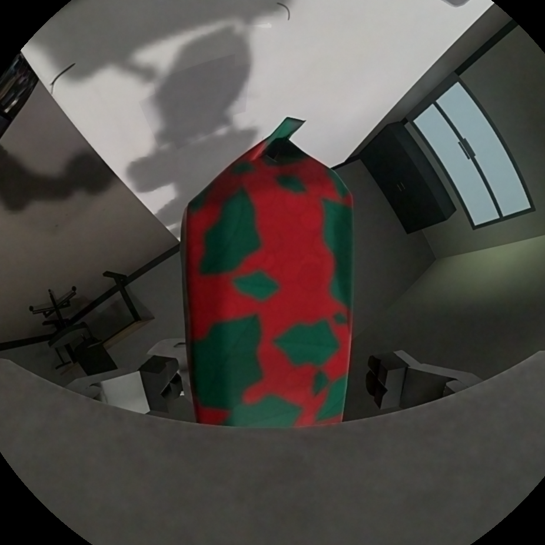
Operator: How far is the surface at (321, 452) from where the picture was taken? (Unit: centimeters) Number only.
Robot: 2.8
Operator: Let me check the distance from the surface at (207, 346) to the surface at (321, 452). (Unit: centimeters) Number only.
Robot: 5.9
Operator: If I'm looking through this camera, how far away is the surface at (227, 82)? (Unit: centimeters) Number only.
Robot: 23.0
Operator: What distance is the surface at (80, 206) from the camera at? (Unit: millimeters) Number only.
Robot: 1115
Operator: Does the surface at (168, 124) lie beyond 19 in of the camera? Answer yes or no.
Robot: No.
